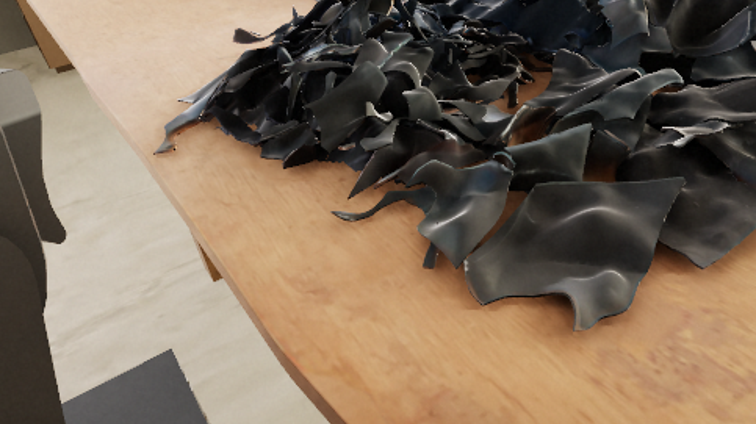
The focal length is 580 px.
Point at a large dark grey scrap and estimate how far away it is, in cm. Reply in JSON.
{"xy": [553, 232], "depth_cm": 28.6}
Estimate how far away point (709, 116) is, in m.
0.33
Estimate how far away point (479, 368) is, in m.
0.23
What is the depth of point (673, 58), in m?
0.41
